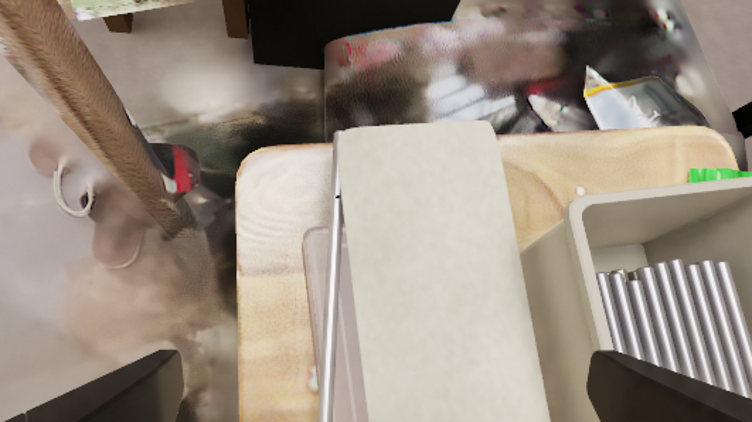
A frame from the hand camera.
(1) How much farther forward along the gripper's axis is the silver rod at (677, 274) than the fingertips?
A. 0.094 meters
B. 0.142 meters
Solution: B
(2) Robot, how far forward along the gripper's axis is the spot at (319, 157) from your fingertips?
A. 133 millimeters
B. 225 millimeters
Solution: B
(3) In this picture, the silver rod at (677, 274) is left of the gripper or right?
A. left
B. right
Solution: B
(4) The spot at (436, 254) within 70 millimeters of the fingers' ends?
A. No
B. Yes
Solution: A
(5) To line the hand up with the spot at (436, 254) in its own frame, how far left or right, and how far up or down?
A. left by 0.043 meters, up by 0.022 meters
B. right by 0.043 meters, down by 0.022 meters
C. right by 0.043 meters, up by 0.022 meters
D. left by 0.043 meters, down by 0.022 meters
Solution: B
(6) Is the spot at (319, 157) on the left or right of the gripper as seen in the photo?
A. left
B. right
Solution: A
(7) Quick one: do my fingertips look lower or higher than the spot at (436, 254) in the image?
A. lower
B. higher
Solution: A
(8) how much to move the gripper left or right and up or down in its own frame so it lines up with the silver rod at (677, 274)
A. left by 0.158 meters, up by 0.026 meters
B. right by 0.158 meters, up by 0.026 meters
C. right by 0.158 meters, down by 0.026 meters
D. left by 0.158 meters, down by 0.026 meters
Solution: C
